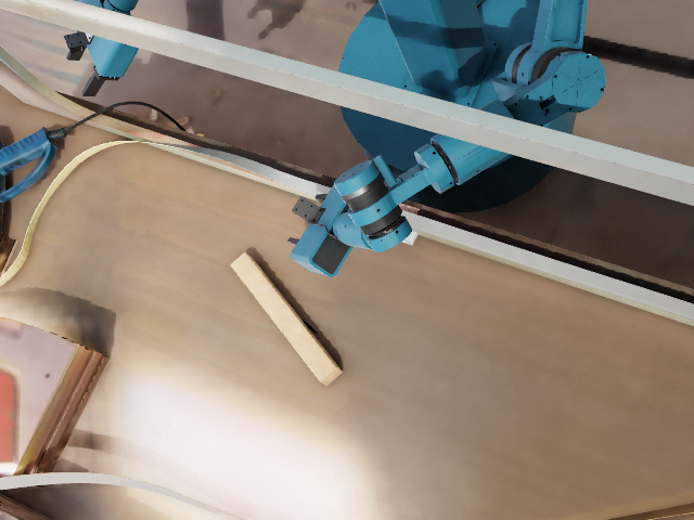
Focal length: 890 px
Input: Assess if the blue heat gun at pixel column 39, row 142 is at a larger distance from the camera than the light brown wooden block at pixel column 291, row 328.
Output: Yes.
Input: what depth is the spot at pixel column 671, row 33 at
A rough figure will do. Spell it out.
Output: Two hundred twenty-eight centimetres.
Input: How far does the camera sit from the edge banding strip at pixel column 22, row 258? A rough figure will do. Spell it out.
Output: One hundred sixty-one centimetres.
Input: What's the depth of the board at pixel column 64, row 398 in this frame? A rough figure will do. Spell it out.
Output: One hundred forty-one centimetres.
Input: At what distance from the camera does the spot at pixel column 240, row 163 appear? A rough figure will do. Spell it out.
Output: One hundred fifty-one centimetres.
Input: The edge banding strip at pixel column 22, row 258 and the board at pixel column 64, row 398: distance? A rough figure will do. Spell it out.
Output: Thirty-three centimetres.
